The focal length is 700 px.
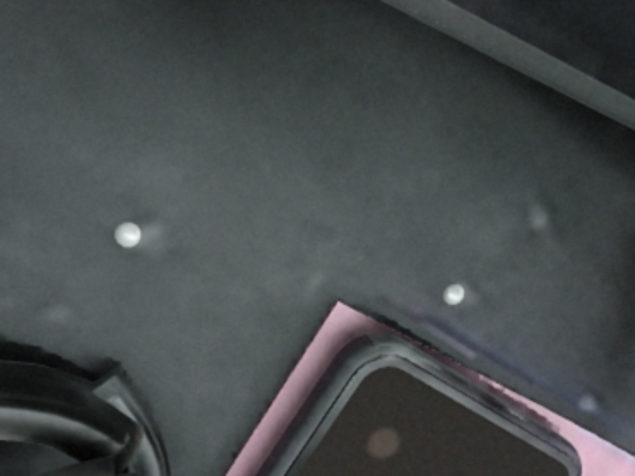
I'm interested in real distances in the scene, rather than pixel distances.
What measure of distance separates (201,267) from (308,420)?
0.041 metres

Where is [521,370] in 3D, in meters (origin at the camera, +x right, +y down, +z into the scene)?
(0.052, 0.034, 0.176)

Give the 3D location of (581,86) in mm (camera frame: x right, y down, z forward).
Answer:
(55, -31, 148)

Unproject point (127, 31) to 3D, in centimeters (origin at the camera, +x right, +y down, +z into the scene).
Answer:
(-3.6, -3.9, 13.6)

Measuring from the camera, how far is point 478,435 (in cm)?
16.0

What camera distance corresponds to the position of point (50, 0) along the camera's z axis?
5.17 inches

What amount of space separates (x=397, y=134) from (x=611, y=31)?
0.150ft

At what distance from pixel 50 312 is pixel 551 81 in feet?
0.386

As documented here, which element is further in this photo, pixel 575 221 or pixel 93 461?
pixel 575 221

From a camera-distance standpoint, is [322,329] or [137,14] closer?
[137,14]

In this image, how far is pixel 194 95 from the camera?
0.141 meters

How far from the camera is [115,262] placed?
14.4cm

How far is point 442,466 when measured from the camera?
6.28 inches

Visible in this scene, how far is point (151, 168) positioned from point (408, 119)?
56 mm

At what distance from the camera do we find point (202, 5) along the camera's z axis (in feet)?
0.454

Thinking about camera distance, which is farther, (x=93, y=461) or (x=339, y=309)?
(x=339, y=309)

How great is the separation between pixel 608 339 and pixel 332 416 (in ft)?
0.261

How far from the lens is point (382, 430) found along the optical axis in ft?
0.503

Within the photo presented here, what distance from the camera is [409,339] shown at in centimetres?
16.3

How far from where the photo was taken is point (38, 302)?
0.142 metres

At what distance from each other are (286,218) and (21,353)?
0.204 ft
